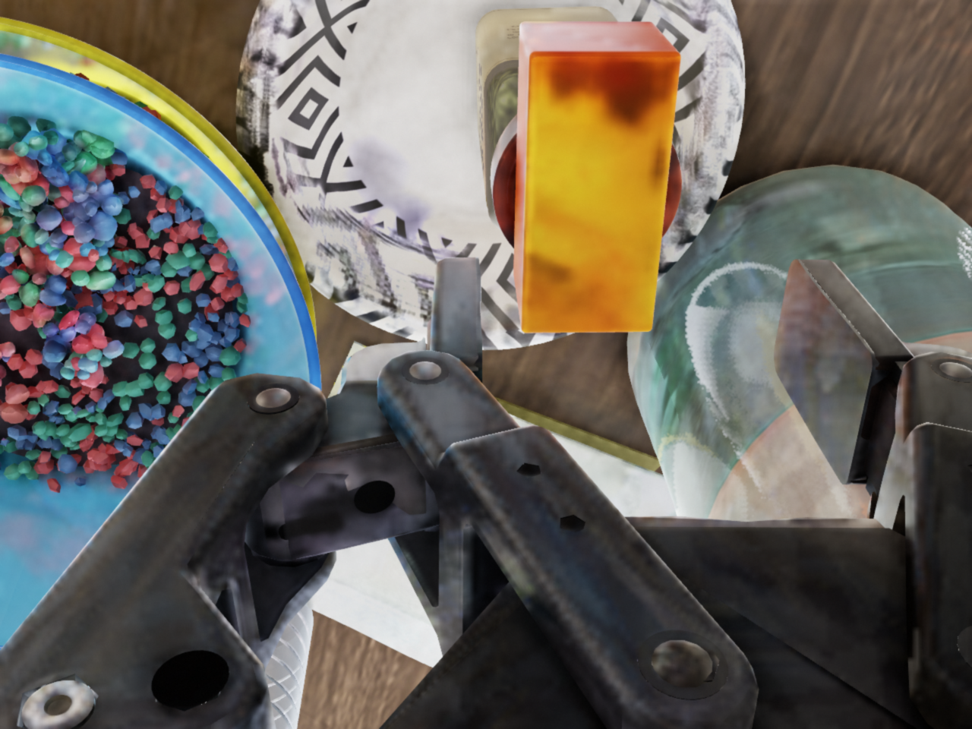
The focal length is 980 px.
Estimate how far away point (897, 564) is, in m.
0.097
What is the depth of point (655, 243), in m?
0.201
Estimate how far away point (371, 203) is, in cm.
32.9
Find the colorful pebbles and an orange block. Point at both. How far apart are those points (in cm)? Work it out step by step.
Colorful pebbles: at (56, 345), depth ≈ 30.4 cm
Orange block: at (579, 68), depth ≈ 18.3 cm
Difference in the image plane ≈ 15.8 cm
Depth difference = 30.4 - 18.3 = 12.1 cm
Distance = √(difference in the image plane² + depth difference²) = √(15.8² + 12.1²) = 19.9 cm
